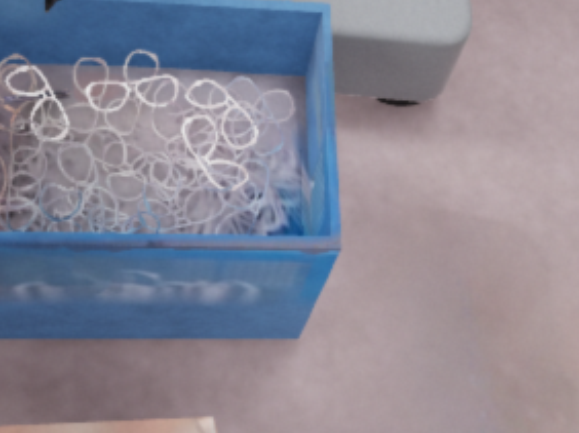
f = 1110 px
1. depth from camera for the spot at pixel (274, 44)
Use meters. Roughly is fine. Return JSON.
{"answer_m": 1.8}
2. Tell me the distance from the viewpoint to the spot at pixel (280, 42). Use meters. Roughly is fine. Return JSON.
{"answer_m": 1.8}
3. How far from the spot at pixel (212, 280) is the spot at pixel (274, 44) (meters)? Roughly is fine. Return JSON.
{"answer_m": 0.4}
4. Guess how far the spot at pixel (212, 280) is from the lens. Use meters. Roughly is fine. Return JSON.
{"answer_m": 1.6}
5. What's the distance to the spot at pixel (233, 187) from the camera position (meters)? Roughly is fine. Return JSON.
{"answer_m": 1.6}
